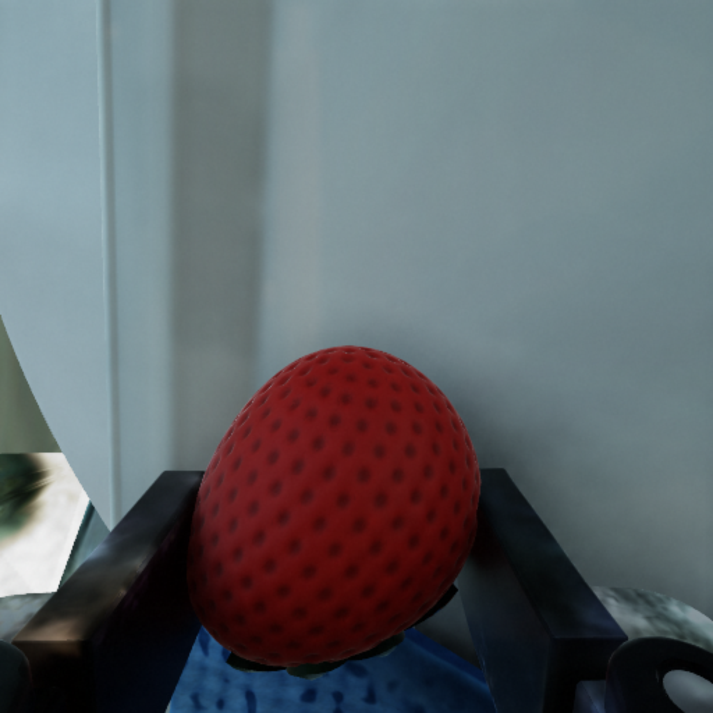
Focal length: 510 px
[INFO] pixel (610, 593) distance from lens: 5 cm
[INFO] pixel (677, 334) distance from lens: 8 cm
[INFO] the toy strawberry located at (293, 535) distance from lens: 6 cm
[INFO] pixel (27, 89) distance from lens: 34 cm
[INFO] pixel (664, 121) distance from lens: 8 cm
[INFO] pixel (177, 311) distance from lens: 11 cm
